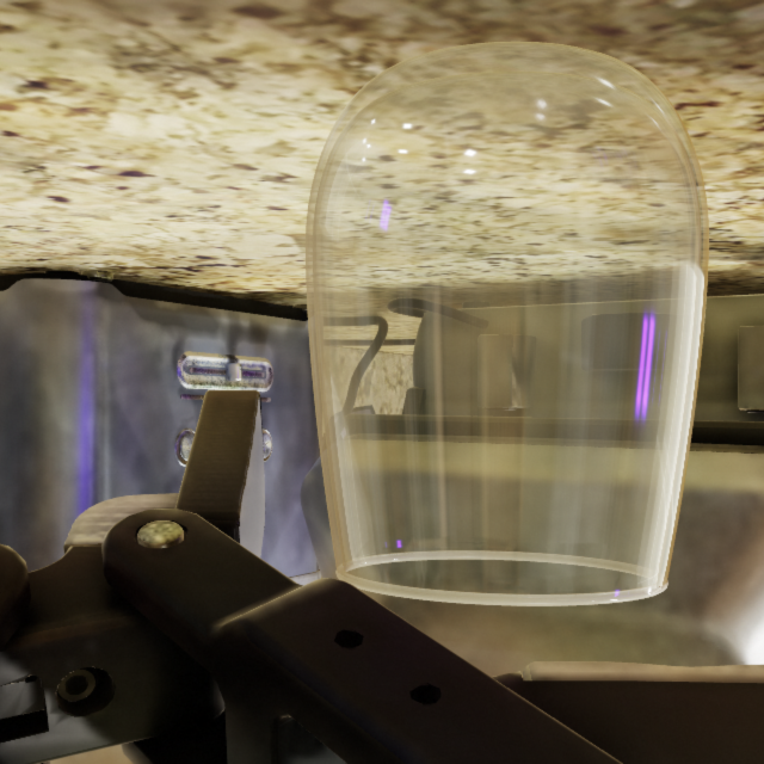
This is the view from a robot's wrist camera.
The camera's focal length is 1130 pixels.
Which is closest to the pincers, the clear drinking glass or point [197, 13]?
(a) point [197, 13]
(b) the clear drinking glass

(b)

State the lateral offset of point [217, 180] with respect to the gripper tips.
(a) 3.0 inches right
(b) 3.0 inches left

(b)

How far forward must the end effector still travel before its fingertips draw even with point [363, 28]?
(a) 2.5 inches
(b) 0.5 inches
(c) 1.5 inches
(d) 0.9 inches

(a)

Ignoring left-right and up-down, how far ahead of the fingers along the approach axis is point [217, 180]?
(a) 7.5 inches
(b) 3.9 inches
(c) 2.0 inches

(a)

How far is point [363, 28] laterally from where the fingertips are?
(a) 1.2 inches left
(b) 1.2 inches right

(a)

